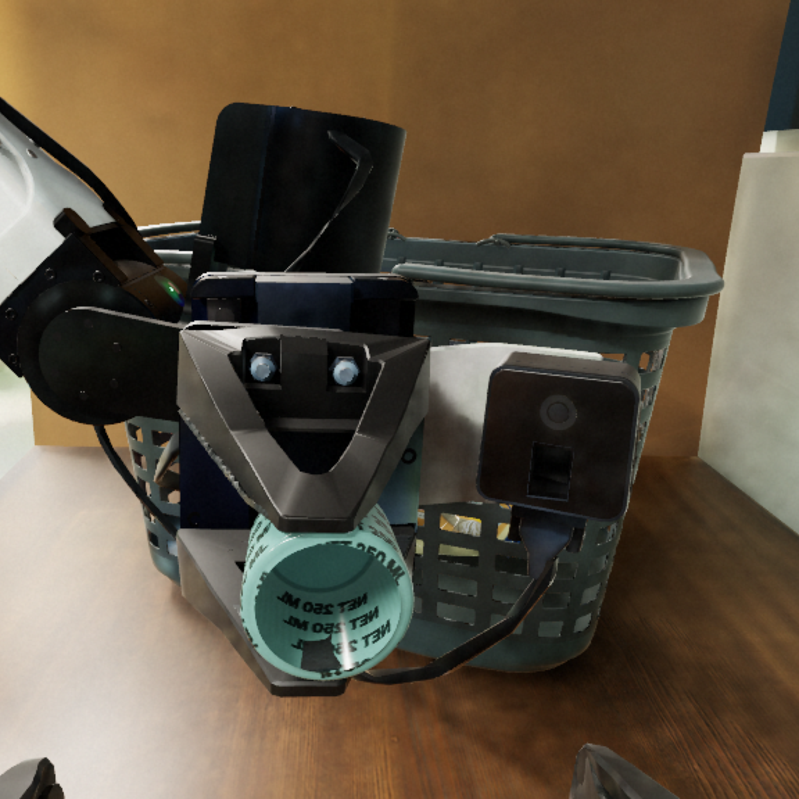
how far to the spot at pixel (272,479) from gripper tips in each direction
[mm] Return JSON. Count right and down and forward as positive.
Answer: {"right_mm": -9, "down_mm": -13, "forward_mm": 65}
From the wrist camera, does the spot at pixel (452,568) show up left or right of the gripper? Return JSON.
Answer: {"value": "right"}
What is the projected distance from the fingertips to the spot at pixel (452,568) along the approach direction, in mm? Return JSON.
Answer: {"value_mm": 362}
